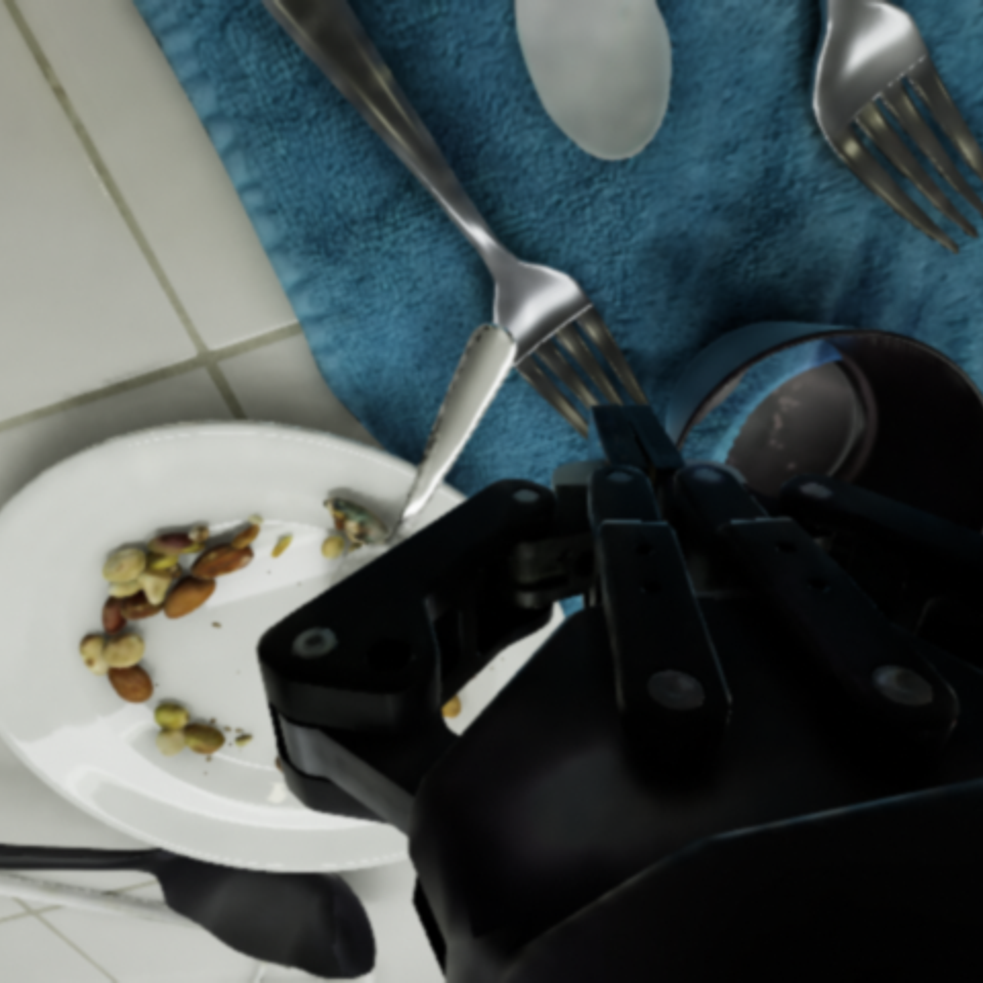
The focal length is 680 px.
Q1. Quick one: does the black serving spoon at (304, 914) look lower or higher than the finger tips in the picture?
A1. lower

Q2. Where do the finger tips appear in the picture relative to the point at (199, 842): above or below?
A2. above

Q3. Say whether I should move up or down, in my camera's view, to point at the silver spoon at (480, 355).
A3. up

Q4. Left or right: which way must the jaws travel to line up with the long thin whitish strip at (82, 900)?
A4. left

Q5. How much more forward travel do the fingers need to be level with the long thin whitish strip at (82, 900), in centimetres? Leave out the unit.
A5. 4.3

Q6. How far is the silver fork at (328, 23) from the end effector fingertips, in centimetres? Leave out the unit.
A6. 11.8

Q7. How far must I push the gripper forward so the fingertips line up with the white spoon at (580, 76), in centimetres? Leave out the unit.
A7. 4.6

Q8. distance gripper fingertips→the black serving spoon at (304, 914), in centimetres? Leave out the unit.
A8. 29.3

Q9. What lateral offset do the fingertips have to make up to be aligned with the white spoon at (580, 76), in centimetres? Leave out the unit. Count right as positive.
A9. -0.7

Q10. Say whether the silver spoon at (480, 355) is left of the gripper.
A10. yes

